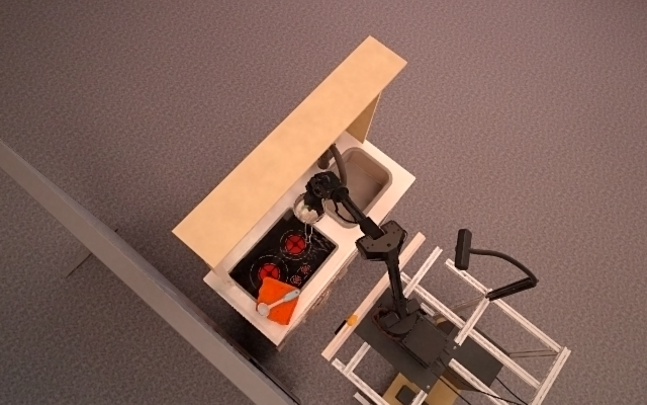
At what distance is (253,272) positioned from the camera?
4.293ft

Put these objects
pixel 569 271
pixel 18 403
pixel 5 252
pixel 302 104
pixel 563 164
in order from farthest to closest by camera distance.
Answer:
1. pixel 563 164
2. pixel 569 271
3. pixel 5 252
4. pixel 18 403
5. pixel 302 104

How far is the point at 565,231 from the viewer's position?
6.973 ft

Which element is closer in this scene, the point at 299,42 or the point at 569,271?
the point at 569,271

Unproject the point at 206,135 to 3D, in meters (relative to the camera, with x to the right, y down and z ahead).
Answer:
(-0.548, -0.316, 2.155)

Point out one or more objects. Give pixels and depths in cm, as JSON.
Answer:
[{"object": "orange square slab", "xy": [276, 291], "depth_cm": 128.9}]

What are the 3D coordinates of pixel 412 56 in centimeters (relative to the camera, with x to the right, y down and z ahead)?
(46.7, -76.3, 239.8)

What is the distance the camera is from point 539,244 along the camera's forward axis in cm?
209.3

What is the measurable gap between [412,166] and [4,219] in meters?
1.811

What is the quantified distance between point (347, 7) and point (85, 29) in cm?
134.6

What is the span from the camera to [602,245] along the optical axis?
6.938ft

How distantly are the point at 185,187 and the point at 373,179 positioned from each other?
3.139ft

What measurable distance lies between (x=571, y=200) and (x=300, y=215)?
1.485 m

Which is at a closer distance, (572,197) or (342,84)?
(342,84)

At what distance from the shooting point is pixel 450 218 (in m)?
2.105

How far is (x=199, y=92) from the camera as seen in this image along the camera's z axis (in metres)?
2.229

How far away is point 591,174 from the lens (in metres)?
2.238

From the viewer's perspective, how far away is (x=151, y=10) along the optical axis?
2.372m
